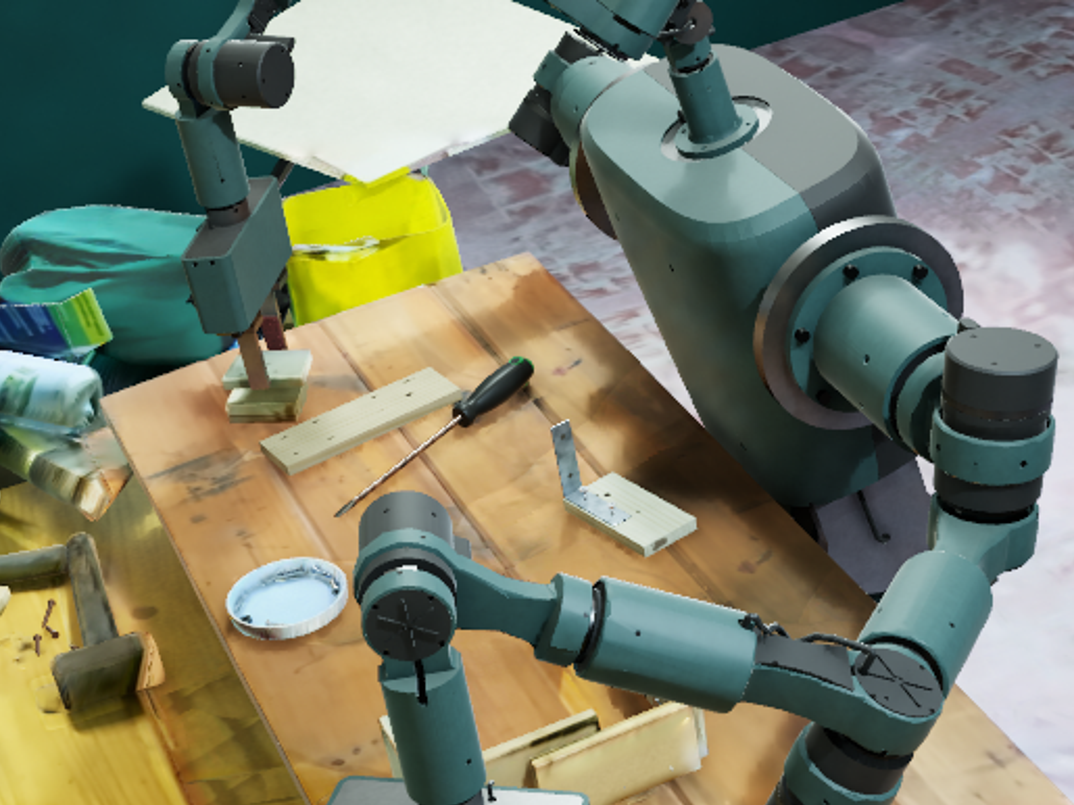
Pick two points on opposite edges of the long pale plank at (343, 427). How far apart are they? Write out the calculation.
True span ≈ 18.1 cm
Edge pixels: (271, 460), (449, 381)
Span in pixels = √((449 - 271)² + (460 - 381)²) = 195 px
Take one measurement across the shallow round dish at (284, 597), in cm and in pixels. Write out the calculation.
True span ≈ 9.9 cm
Edge pixels: (227, 610), (346, 587)
Span in pixels = √((346 - 227)² + (610 - 587)²) = 121 px
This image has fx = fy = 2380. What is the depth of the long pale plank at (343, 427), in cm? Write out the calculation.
Depth = focal length × true span / span in pixels = 2380 × 18.1 / 195 = 220.9 cm
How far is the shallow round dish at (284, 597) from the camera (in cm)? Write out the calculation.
Depth = focal length × true span / span in pixels = 2380 × 9.9 / 121 = 194.7 cm
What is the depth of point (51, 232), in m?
2.680
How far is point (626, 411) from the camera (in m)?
2.073
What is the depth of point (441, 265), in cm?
246.6
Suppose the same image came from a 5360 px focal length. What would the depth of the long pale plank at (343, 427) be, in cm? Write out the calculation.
Depth = focal length × true span / span in pixels = 5360 × 18.1 / 195 = 497.5 cm
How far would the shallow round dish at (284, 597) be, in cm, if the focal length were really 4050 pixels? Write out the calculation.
Depth = focal length × true span / span in pixels = 4050 × 9.9 / 121 = 331.4 cm
